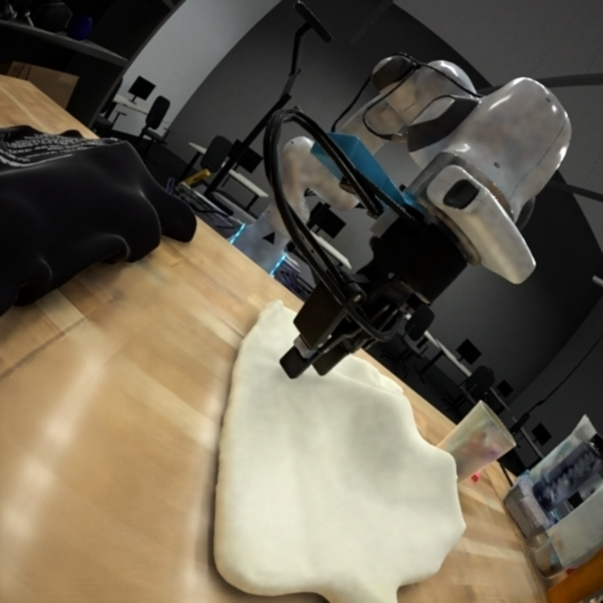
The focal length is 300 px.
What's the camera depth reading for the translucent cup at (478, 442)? 36.0 centimetres from the camera.
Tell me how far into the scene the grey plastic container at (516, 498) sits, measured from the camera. I'd say 44.9 centimetres.
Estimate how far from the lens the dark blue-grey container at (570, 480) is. Its depth is about 38.5 centimetres.
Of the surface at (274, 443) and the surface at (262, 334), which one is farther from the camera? I'd go with the surface at (262, 334).
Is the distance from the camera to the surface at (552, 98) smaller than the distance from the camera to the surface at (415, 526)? yep
